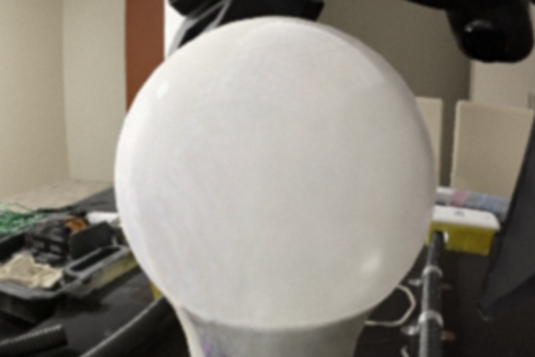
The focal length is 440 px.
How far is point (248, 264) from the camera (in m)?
0.057
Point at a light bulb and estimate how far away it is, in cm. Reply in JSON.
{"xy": [325, 157], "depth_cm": 5.4}
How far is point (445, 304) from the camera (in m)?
0.460
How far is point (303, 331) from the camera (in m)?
0.068
